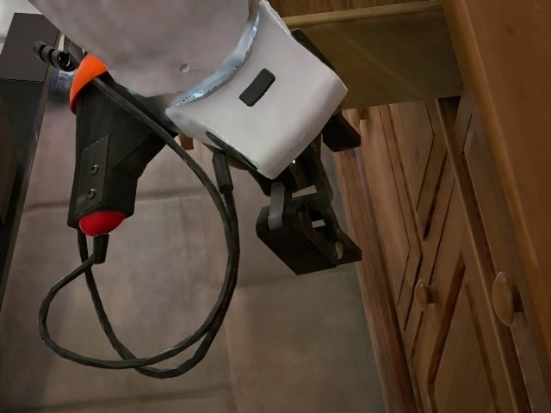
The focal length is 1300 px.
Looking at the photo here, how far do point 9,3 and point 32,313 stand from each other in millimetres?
547

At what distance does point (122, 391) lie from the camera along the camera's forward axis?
1713 millimetres

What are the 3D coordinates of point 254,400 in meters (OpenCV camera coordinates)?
(-0.028, 0.255, 1.710)

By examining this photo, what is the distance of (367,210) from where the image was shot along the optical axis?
1725 millimetres

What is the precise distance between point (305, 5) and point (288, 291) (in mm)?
620

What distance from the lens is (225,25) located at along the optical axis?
661 mm

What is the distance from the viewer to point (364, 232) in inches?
67.40

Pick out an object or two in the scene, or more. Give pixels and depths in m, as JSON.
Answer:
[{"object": "wooden furniture", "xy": [383, 169], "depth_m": 1.573}]

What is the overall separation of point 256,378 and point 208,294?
140mm

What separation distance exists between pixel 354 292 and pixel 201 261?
21.6 cm

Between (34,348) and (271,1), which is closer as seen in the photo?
(271,1)

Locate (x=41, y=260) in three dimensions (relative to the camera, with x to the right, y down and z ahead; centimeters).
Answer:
(-32.5, 7.5, 181.2)

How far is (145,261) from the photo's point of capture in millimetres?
1814

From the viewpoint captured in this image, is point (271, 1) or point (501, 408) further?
point (271, 1)

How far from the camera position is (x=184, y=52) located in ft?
2.15

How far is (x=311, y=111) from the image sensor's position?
2.172 ft

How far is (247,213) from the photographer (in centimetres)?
185.7

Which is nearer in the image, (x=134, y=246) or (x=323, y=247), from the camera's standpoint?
(x=323, y=247)
